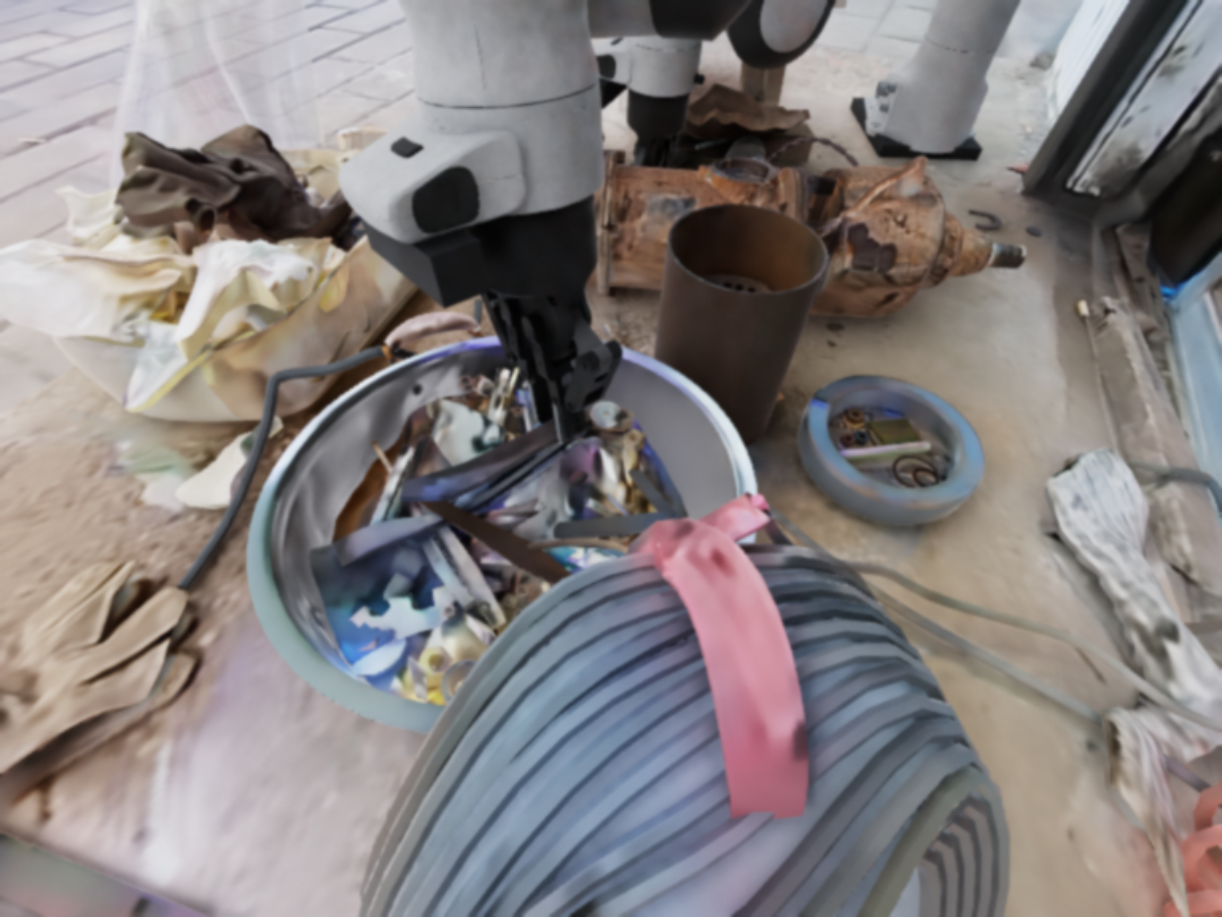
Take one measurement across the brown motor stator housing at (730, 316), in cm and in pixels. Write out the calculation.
True size ~ 12.3 cm
Endpoints: (662, 291), (798, 342)
Size in the image = sqrt((798 - 662)**2 + (342 - 291)**2) = 145 px
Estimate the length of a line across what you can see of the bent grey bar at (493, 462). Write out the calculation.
True size ~ 11.5 cm
Endpoints: (403, 501), (556, 436)
Size in the image = sqrt((556 - 403)**2 + (501 - 436)**2) = 166 px
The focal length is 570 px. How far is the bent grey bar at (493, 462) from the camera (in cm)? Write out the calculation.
Depth = focal length * true size / size in the image = 570 * 11.5 / 166 = 39.5 cm
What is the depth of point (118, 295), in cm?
48.7
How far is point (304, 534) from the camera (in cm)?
38.6
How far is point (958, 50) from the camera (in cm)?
85.7
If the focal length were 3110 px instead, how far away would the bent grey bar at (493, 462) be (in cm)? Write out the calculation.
Depth = focal length * true size / size in the image = 3110 * 11.5 / 166 = 215.5 cm
